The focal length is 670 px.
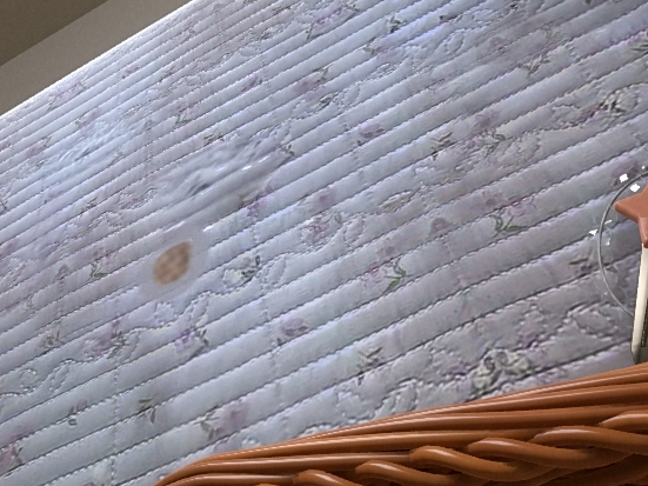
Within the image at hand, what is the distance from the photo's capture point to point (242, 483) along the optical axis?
140 mm

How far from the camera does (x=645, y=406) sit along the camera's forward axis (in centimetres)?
11.4

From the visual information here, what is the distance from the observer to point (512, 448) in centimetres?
11.8

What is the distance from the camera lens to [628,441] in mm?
111

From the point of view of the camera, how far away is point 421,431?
5.08 inches

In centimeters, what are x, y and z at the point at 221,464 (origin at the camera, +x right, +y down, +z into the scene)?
(-2.1, 4.6, 14.4)

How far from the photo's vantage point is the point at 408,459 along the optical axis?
0.128 meters

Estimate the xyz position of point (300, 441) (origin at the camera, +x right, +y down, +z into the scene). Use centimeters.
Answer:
(-0.5, 4.1, 14.0)

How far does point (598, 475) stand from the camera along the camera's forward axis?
4.77 inches

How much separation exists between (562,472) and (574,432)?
12 mm

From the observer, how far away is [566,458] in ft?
0.377

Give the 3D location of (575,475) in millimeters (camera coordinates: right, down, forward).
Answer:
(48, 44, 127)

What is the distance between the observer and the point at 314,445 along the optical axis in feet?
0.450
